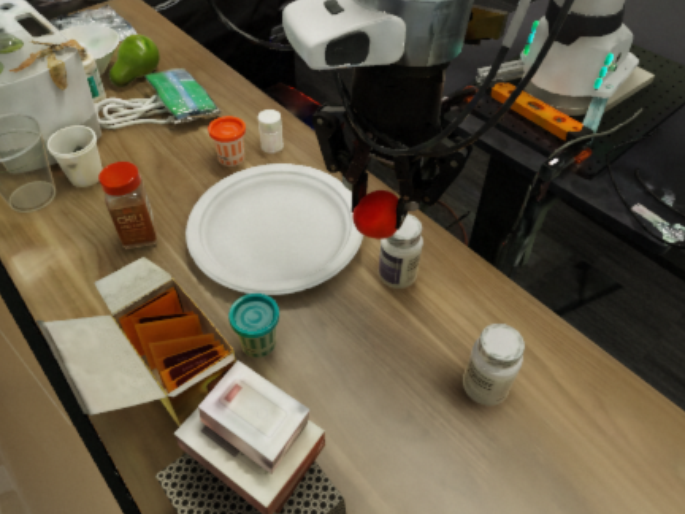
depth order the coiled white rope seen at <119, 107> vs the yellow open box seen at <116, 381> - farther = The coiled white rope.
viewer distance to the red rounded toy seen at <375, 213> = 52.6 cm.
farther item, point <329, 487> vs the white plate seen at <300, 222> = The white plate seen at <300, 222>.
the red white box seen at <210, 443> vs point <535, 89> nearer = The red white box seen at <210, 443>.
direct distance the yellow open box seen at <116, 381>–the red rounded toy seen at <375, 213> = 26.4 cm.
